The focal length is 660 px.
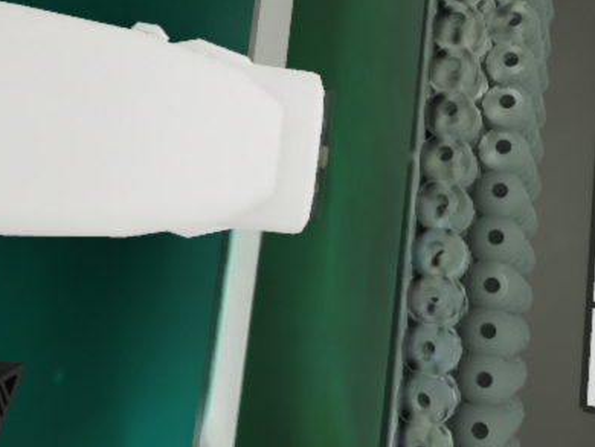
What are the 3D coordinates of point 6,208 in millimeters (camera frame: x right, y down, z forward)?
(-86, -5, 195)

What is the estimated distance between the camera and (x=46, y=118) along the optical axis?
19.3 centimetres

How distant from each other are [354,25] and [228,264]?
1.066ft

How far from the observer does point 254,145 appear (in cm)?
22.0

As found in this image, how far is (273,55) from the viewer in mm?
484

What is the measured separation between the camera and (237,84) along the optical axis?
0.214m

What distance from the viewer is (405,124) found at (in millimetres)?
837

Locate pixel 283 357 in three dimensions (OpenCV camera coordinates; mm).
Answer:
(-12, 112, 548)

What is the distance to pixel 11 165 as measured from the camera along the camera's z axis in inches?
7.58

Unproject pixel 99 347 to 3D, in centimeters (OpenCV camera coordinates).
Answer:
(-10.3, 6.4, 34.2)

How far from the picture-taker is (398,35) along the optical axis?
2.591 ft

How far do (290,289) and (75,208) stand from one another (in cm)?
36.4

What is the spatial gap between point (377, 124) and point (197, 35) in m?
0.365

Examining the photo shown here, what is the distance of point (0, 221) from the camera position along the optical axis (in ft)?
0.644

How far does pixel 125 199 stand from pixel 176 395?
0.778ft

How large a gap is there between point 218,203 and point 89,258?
14.0 centimetres

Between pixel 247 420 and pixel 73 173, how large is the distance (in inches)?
13.55

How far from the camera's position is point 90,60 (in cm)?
19.3
